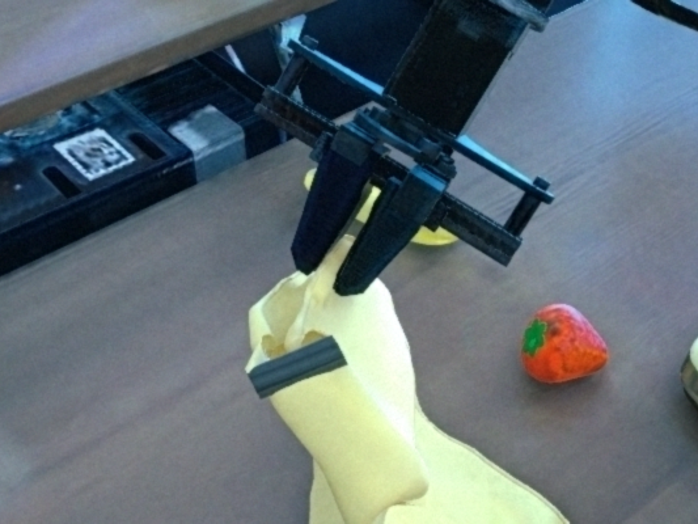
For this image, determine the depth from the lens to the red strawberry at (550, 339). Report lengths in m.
0.486 m
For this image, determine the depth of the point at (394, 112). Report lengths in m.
0.323 m
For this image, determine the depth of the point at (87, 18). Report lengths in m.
0.578 m
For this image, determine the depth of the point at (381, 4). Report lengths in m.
0.853 m
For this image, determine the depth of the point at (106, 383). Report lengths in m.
0.508 m
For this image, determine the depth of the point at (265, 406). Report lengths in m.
0.496 m
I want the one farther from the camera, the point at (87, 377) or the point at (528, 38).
the point at (528, 38)
